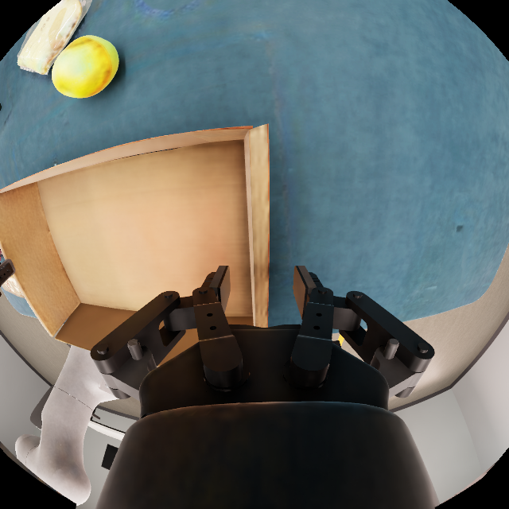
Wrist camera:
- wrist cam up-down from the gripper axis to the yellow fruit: 19.4 centimetres up
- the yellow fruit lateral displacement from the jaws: 15.2 centimetres left
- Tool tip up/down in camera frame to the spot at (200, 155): up
